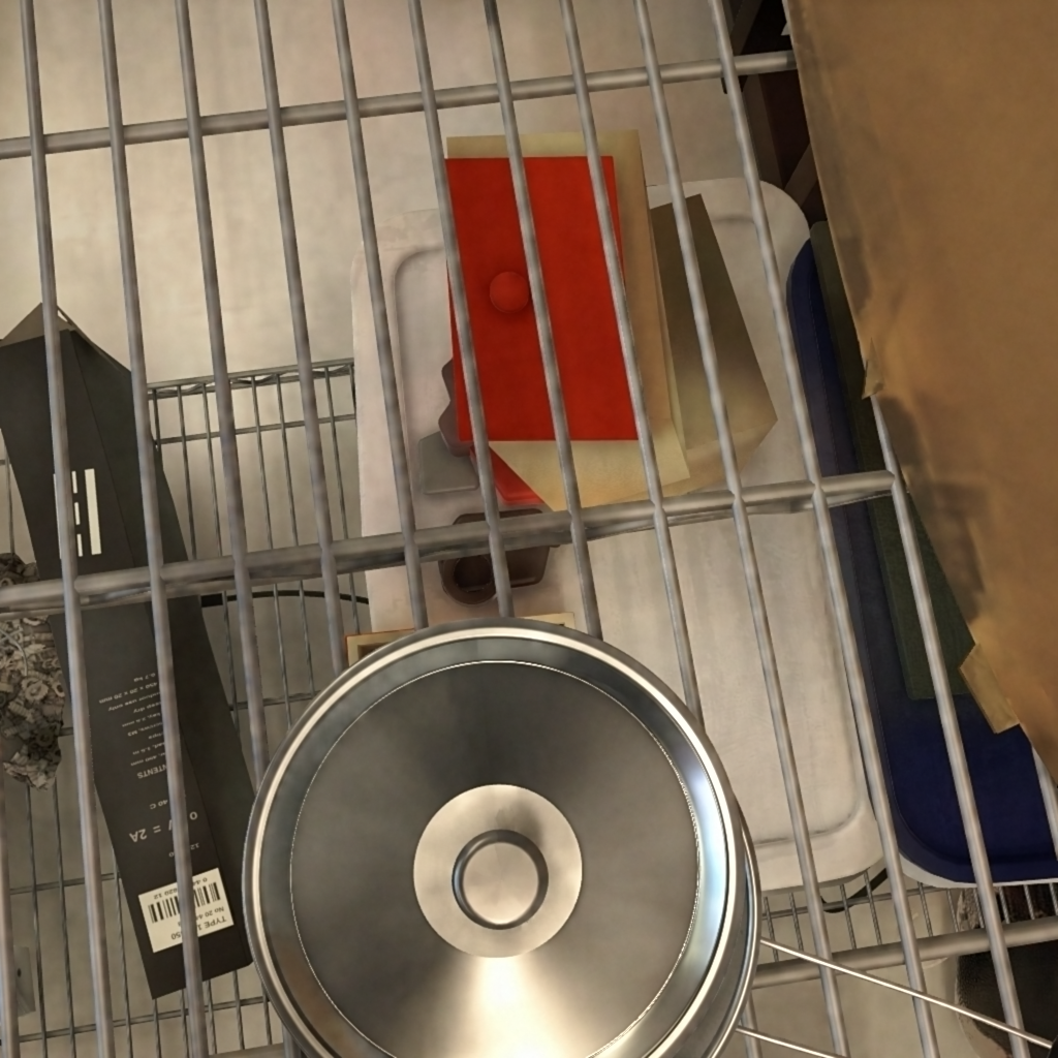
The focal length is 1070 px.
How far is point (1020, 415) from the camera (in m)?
0.241
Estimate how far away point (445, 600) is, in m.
0.678
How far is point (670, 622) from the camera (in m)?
0.679
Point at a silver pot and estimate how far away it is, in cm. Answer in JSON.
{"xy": [743, 974], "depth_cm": 21.1}
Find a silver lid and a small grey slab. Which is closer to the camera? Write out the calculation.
Silver lid: pixel (537, 860), depth: about 20.0 cm
Small grey slab: pixel (456, 471), depth: about 68.7 cm
Depths: 20.0 < 68.7
Answer: silver lid
